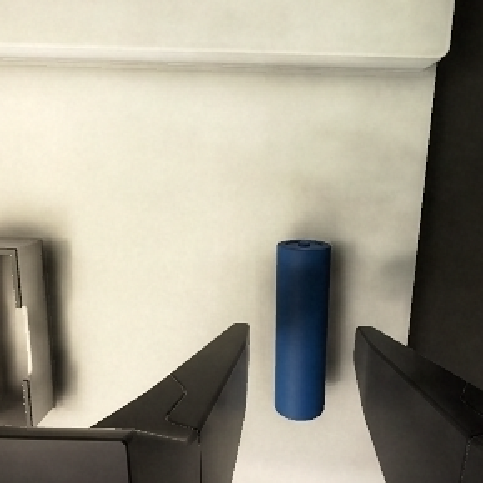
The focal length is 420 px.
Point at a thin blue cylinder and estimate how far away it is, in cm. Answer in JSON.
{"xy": [310, 375], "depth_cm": 11.5}
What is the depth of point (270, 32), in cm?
9.9
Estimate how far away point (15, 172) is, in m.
0.119
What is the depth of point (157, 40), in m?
0.099
